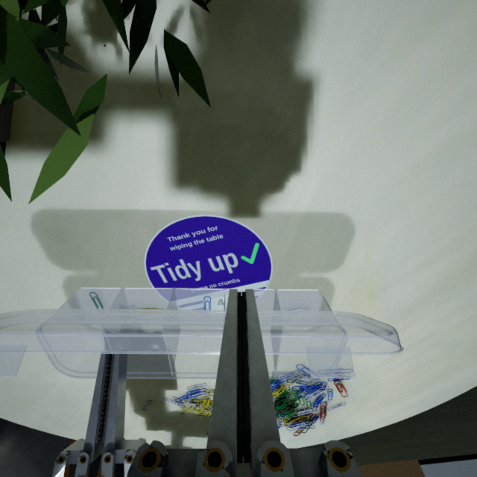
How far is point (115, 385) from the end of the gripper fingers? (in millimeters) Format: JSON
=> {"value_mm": 178}
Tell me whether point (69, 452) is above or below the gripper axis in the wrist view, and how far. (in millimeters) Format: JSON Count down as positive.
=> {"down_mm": 166}
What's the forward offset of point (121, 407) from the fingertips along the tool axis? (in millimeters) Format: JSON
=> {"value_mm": 37}
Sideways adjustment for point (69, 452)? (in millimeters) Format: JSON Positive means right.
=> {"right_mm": -147}
